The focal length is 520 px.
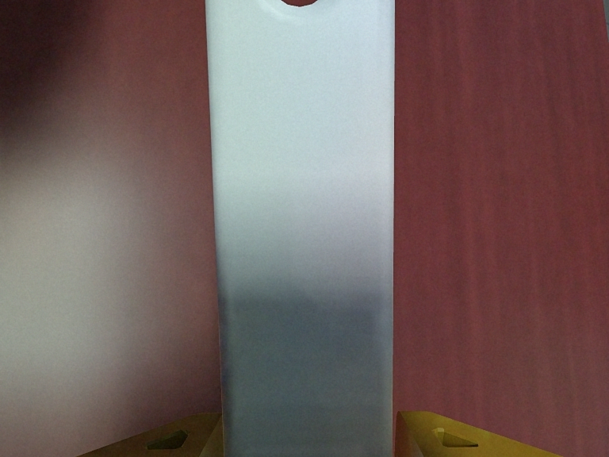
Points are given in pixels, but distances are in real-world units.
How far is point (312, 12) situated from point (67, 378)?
15.3 centimetres

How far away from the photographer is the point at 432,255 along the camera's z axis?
0.737ft

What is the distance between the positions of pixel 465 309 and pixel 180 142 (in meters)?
0.14

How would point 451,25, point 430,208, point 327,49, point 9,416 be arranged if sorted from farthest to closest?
point 451,25 → point 430,208 → point 9,416 → point 327,49

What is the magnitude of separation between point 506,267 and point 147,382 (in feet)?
0.53

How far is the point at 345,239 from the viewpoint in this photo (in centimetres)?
6.7

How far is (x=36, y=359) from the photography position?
0.17 meters

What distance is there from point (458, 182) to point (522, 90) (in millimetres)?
68

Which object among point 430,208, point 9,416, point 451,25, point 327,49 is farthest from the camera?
point 451,25

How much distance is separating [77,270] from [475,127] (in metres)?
0.19

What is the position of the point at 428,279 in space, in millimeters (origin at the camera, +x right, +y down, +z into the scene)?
(53, 22, 221)

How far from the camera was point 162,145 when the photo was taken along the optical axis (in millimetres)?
197

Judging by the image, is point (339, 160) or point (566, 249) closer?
point (339, 160)

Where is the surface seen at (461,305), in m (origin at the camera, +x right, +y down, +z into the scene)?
(0.068, 0.034, 0.224)

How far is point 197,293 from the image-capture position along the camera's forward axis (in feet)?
0.62

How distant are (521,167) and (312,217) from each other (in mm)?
213

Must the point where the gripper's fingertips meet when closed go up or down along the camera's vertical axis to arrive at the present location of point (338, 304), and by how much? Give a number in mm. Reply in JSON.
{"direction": "up", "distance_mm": 26}

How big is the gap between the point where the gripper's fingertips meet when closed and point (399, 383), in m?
0.12

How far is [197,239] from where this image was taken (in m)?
0.19

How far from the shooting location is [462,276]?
0.746ft

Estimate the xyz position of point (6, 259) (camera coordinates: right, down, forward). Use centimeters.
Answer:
(-9.9, 1.0, 17.2)

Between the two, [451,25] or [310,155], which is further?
[451,25]

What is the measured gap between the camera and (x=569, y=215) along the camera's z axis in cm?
25.4

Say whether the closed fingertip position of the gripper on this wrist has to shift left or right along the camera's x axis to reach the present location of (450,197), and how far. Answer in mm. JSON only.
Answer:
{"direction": "right", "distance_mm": 66}

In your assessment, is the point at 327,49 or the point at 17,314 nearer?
the point at 327,49

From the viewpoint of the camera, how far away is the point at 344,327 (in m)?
0.07

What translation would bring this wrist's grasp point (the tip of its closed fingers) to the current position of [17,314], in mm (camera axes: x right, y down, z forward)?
(-95, -8, 80)
